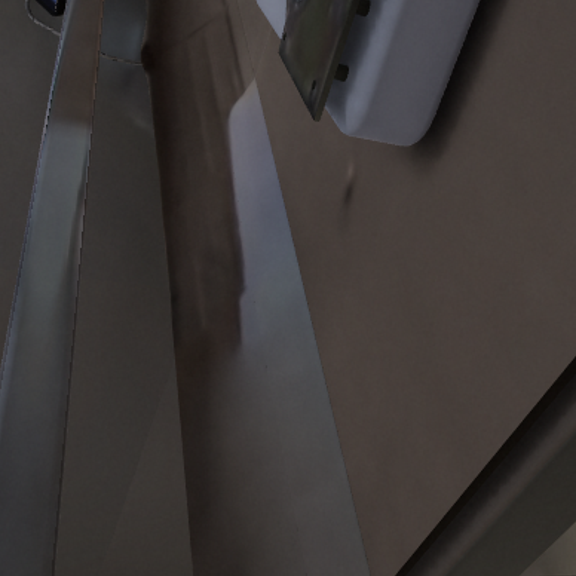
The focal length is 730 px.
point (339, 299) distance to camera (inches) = 9
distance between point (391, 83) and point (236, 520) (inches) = 6
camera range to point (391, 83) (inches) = 6
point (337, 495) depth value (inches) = 8
